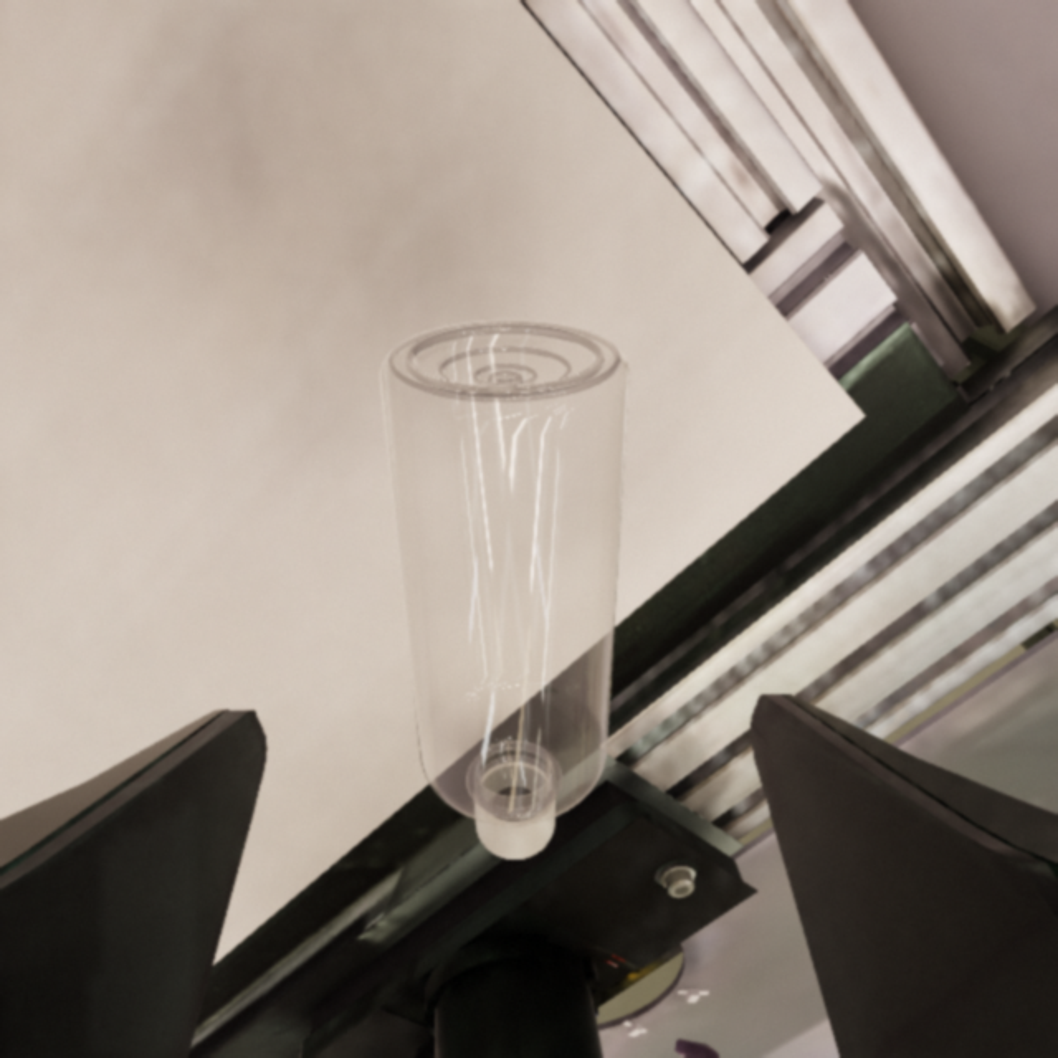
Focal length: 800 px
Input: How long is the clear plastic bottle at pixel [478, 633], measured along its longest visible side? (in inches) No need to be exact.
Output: 5in.
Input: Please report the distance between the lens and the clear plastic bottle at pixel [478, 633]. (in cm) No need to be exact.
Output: 19cm.
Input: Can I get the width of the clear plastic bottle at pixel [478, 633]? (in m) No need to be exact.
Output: 0.05m.
